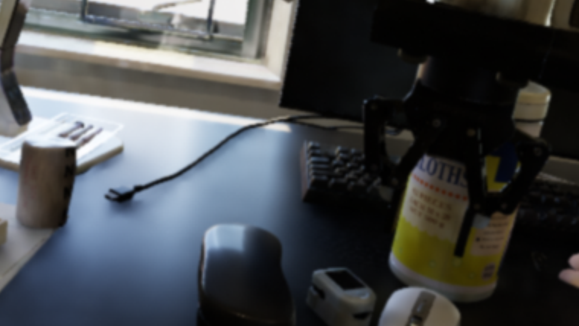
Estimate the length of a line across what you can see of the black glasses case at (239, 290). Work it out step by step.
Actual span ≈ 7.0 cm
Endpoints: (198, 290), (289, 290)
Apparent span = 289 - 198 = 91 px
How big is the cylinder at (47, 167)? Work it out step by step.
Actual span ≈ 8.7 cm
Endpoints: (40, 228), (51, 135)
Apparent span = sqrt((51 - 40)^2 + (228 - 135)^2) = 94 px
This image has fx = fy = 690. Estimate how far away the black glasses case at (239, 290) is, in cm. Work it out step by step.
Distance from the camera = focal length * actual span / apparent span = 690 * 7.0 / 91 = 53.1 cm
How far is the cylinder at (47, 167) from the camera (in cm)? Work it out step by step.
Distance from the camera = focal length * actual span / apparent span = 690 * 8.7 / 94 = 63.9 cm
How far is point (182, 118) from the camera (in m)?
1.10
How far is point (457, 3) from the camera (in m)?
0.46
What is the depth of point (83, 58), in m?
1.21
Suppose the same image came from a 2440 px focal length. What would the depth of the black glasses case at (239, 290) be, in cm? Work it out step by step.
Distance from the camera = focal length * actual span / apparent span = 2440 * 7.0 / 91 = 187.7 cm
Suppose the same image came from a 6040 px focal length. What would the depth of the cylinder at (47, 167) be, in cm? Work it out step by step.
Distance from the camera = focal length * actual span / apparent span = 6040 * 8.7 / 94 = 559.0 cm
